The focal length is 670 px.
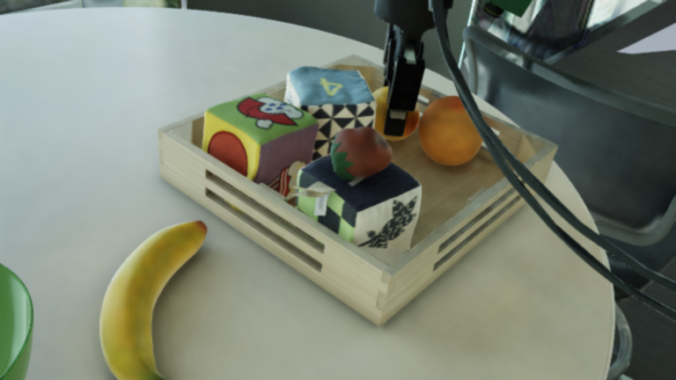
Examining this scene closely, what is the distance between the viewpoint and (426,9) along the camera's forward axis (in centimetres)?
65.3

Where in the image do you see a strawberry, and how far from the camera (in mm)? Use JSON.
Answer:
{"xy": [362, 157], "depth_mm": 536}

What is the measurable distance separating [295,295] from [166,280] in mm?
105

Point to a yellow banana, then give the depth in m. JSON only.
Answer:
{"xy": [132, 304], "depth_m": 0.475}

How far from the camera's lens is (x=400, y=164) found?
0.74m

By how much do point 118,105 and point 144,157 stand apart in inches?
4.69

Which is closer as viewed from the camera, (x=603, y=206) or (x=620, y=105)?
(x=620, y=105)

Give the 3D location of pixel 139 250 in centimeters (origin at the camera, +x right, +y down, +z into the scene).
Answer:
(-15.5, 4.7, 52.5)

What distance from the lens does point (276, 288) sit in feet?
1.85

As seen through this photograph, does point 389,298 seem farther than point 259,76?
No

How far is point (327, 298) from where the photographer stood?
561 mm

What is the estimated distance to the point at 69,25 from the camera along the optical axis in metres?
0.95

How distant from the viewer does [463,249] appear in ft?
2.02

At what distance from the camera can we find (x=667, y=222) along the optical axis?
48.09 inches

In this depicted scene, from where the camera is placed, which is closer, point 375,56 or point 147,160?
point 147,160

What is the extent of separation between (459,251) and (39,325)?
0.35 metres

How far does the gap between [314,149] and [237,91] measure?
20.7 centimetres

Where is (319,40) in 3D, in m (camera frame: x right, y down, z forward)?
(-0.027, -0.223, 1.009)

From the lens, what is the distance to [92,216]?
61.3 centimetres
